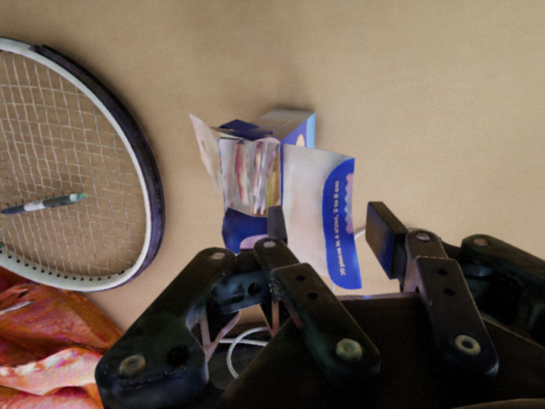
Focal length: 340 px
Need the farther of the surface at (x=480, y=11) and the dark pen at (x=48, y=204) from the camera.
The dark pen at (x=48, y=204).
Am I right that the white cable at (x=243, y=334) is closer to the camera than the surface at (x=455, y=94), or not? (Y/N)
N.
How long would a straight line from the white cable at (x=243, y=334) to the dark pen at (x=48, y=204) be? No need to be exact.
10 inches.
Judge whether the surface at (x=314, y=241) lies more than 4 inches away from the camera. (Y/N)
Y.
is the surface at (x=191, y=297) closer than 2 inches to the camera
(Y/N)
N.
